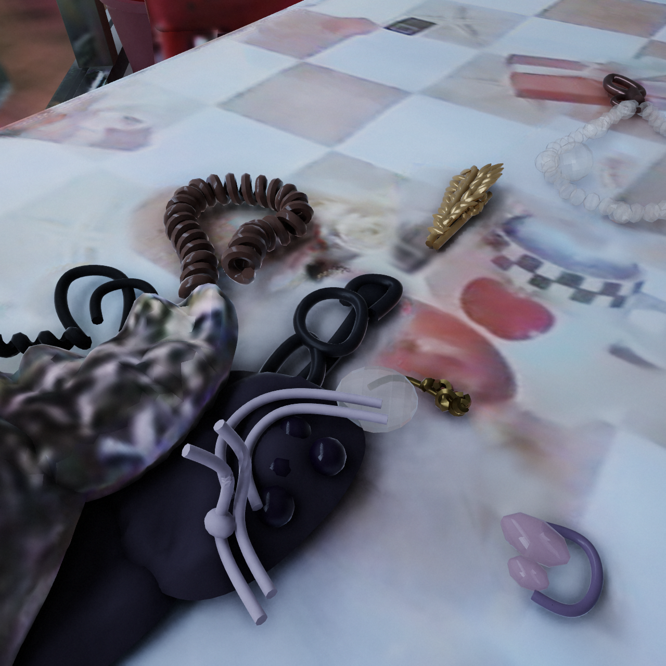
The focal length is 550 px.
Tell me the distance from the viewpoint to the purple hair accessory near (543, 547).
roughly 4.1 inches

For this image, determine the depth of point (120, 388).
roughly 4.2 inches

how about point (196, 456), is it farther than 5.2 inches from the camera
no

What's the depth of the gold leaf clip near (480, 183) in this frame?
roughly 7.4 inches

How far is the gold leaf clip near (480, 183) from the purple hair accessory near (543, 547)?
roughly 5.0 inches

How much more distant than point (252, 612) is the brown coil hair tie near (245, 243)?
roughly 2.7 inches

how far apart point (36, 423) and the brown coil hair tie near (245, 243)
roughly 2.9 inches

Quick one: depth of the black looped hair pin near (371, 299)?
roughly 6.1 inches

